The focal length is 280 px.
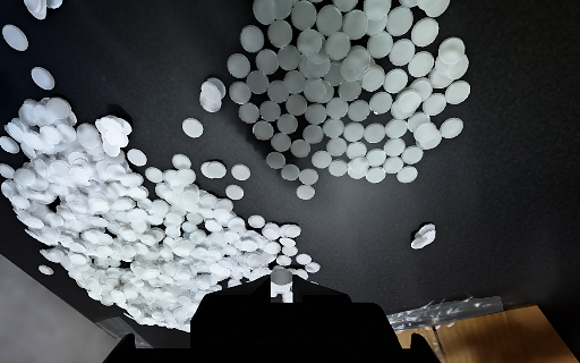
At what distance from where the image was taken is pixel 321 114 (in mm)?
204

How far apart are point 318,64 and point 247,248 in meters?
0.18

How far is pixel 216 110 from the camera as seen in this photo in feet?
0.68

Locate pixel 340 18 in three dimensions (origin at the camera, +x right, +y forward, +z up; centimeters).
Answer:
(3.0, 16.9, 9.7)

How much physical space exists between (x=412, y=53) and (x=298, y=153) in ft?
0.33

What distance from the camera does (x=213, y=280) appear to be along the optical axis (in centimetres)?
30.3

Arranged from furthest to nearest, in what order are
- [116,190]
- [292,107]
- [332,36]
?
[116,190] → [292,107] → [332,36]

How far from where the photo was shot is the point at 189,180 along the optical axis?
24.1 cm

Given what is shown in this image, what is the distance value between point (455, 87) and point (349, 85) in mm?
70

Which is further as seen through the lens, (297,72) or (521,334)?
(521,334)

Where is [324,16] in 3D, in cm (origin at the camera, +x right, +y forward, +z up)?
(2.1, 17.0, 9.9)

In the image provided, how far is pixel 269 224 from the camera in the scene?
10.36 inches

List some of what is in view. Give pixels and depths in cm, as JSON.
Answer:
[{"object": "grey disc", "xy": [287, 275], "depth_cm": 18.1}, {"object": "white disc", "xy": [100, 277], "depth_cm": 31.2}]

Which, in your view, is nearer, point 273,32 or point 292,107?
point 273,32

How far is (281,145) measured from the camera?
0.722ft

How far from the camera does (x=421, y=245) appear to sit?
0.26 metres

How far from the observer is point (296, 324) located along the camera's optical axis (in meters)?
0.10

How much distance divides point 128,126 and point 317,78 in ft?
0.47
